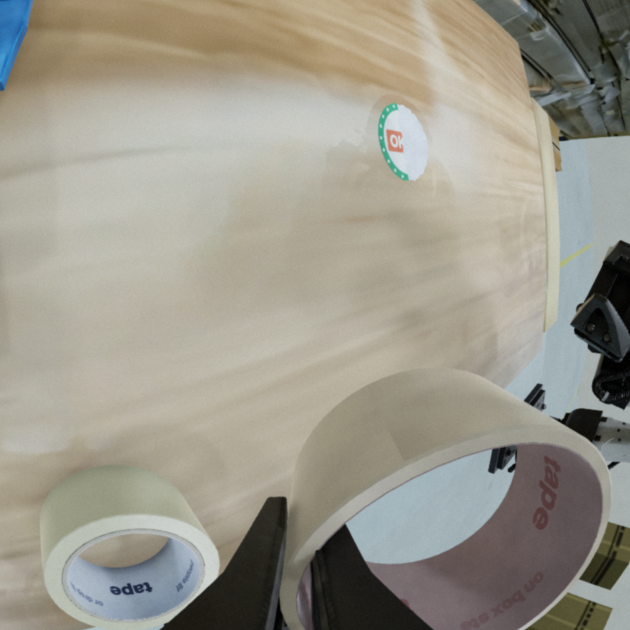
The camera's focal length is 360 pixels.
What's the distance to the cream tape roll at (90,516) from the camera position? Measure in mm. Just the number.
127
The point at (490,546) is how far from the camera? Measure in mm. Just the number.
99
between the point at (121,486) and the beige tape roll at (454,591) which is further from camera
point at (121,486)
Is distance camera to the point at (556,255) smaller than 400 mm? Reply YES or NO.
NO
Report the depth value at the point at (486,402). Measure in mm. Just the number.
71
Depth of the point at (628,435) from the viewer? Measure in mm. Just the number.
381
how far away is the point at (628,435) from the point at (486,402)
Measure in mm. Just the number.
565
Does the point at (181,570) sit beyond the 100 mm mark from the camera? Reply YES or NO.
YES
